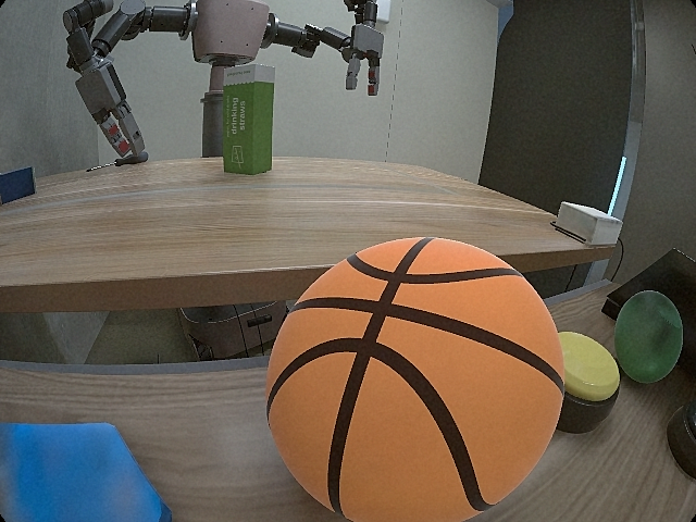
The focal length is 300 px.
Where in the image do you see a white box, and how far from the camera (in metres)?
(596, 231), 0.321 metres

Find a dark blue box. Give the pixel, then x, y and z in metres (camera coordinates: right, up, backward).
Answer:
(23,182), at (-0.642, 0.156, -0.315)

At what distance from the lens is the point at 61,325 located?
32.13 inches

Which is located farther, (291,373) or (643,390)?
(643,390)

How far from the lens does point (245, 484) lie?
0.10m

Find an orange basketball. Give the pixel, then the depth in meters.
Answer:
[434,368], 0.058 meters

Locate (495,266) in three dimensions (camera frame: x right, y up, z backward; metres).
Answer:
(0.043, -0.002, -0.080)

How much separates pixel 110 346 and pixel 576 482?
1.67 metres

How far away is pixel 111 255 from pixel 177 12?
1065 millimetres

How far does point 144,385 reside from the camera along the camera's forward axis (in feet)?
0.46

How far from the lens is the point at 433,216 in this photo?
34.3 centimetres

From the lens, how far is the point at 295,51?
1099 mm

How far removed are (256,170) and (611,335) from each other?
1.906 ft

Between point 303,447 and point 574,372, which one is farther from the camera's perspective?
point 574,372

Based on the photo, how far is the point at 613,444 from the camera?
0.11m

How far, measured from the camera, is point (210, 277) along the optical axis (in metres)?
0.17

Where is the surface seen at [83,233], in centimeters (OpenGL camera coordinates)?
(-25.2, 2.6, -20.2)

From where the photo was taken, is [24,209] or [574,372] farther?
[24,209]

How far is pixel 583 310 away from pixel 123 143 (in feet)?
3.40

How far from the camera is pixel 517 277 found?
0.08 metres
